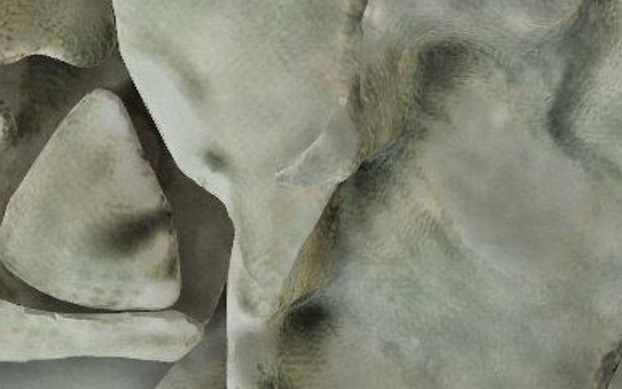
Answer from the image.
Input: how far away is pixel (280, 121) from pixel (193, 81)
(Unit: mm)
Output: 17 mm.
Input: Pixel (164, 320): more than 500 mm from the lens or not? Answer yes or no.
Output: No.
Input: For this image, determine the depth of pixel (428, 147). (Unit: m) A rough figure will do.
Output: 0.22 m.
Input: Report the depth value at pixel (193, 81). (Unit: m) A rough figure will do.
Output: 0.20 m.
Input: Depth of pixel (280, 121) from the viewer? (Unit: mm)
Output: 196 mm.
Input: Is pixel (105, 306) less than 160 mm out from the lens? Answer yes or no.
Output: No.
